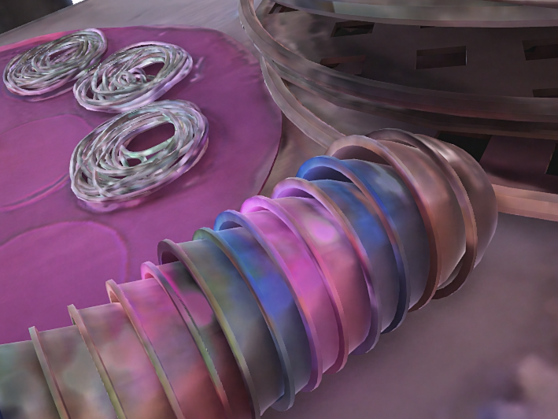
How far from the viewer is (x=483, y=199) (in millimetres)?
177

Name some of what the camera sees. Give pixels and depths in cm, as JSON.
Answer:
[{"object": "noodle swirl", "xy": [97, 183], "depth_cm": 28.5}, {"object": "small coloured cup", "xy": [481, 221], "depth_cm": 17.6}, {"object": "tray", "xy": [452, 9], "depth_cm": 17.0}]

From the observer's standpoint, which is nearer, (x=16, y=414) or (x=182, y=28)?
(x=16, y=414)

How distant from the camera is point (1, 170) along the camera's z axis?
1.061 feet

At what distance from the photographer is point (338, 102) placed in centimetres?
24.3

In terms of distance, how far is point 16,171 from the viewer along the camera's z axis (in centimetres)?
31.9

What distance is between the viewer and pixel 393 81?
0.245m

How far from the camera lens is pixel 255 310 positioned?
15.5 centimetres

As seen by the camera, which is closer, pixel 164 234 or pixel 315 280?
pixel 315 280

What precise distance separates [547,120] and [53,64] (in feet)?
1.126

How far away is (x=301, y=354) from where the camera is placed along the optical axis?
159mm

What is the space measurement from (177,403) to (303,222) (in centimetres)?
5.9

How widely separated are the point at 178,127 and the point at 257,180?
0.063 metres

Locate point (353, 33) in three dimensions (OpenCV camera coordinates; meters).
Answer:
(0.044, -0.104, 0.341)

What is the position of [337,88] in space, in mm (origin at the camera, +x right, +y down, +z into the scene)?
(24, -49, 234)

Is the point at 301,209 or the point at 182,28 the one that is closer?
the point at 301,209

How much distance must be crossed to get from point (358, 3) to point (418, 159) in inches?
2.24

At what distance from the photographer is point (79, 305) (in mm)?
233
